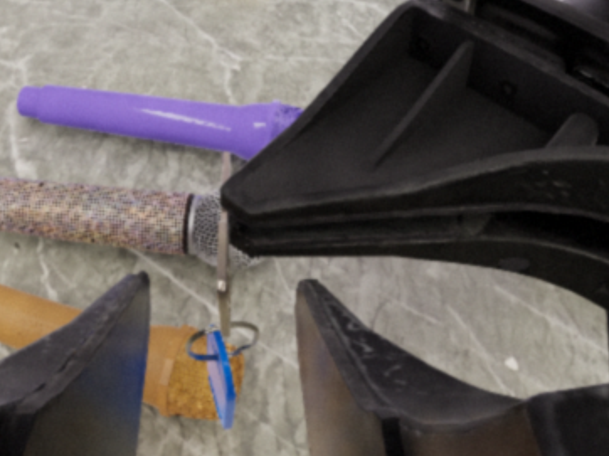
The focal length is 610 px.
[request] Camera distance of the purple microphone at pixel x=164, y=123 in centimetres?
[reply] 42.2 centimetres
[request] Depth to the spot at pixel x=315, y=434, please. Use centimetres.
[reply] 12.2 centimetres
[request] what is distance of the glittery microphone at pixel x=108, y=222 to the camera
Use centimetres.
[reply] 35.4 centimetres
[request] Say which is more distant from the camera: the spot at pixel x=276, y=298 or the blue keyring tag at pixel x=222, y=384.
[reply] the spot at pixel x=276, y=298
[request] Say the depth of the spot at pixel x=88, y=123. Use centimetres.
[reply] 43.1 centimetres
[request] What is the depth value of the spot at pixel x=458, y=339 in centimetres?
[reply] 37.0 centimetres
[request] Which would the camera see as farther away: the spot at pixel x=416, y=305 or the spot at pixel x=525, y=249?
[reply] the spot at pixel x=416, y=305
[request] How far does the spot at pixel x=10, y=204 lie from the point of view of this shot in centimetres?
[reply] 35.3 centimetres
